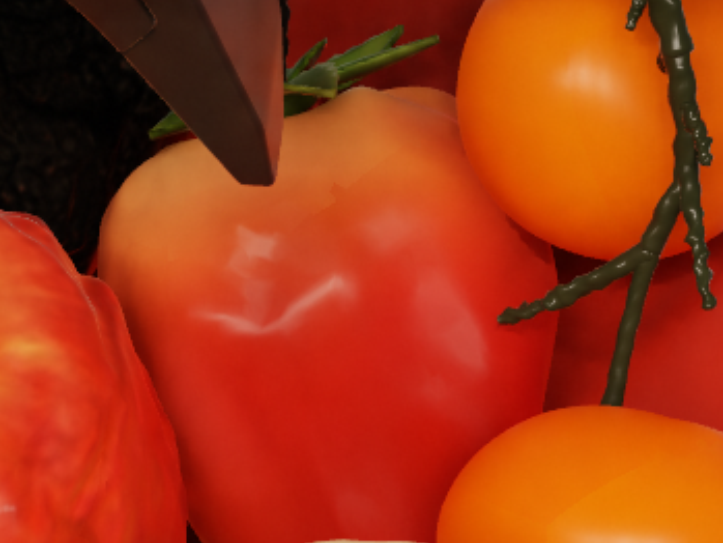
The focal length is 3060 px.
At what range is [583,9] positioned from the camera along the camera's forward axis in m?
0.380

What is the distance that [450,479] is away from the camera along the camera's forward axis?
39.0 centimetres

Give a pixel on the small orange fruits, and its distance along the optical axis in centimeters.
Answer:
[597,94], 37.8 centimeters

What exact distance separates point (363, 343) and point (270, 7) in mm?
67

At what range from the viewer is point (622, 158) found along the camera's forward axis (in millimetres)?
379

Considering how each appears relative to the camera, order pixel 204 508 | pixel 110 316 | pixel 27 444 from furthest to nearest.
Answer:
pixel 204 508 → pixel 110 316 → pixel 27 444

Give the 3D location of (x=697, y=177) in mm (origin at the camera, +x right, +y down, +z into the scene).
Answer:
(41, -12, 373)

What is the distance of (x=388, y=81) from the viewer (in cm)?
44.1

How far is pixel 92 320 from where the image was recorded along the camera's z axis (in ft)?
1.181

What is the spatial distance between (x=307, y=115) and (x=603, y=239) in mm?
42

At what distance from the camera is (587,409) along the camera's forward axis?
0.373 m

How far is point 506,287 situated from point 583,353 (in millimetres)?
30

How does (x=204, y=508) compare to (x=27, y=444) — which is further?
(x=204, y=508)

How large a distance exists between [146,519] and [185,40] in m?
0.080

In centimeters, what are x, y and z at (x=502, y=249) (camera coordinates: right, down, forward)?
(1.8, -0.3, 39.3)

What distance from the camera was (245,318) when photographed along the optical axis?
385 millimetres

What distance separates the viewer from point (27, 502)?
345mm

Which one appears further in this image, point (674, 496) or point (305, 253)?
point (305, 253)
